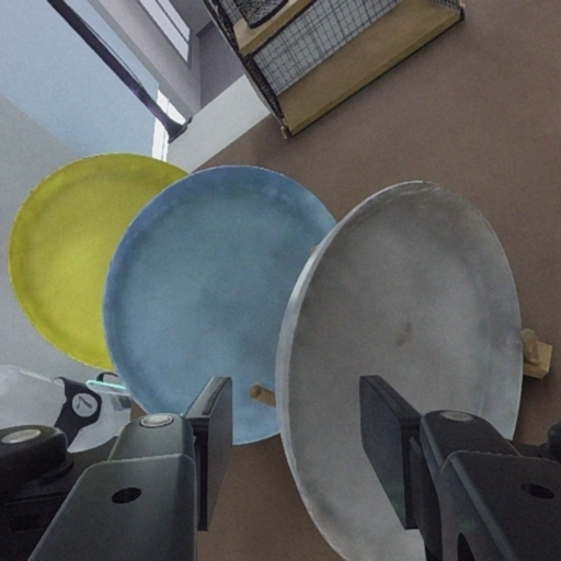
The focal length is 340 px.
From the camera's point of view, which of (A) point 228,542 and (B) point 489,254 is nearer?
(B) point 489,254

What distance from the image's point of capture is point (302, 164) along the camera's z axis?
528 mm

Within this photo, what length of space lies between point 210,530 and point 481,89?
1.821 ft

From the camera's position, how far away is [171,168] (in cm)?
30.0

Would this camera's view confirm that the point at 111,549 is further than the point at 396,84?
No

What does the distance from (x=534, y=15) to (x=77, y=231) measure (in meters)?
0.576

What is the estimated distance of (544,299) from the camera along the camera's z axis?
0.835 ft

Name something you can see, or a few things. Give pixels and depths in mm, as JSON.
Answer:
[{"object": "black pen holder", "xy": [265, 14], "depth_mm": 474}, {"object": "wooden plate rack", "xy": [533, 355], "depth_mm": 209}]

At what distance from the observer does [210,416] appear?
2.78 inches

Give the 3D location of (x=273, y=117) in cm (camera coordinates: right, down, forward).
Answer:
(-1.4, -32.6, 67.4)

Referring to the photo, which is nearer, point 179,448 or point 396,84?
point 179,448

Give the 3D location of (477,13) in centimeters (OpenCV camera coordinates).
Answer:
(28.2, -38.2, 48.2)

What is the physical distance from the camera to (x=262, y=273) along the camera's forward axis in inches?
9.72

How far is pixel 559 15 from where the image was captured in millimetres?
394

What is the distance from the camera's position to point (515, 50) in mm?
403

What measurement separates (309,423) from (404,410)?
3.24 inches

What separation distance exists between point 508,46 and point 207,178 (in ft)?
1.448

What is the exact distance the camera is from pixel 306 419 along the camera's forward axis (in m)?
0.145
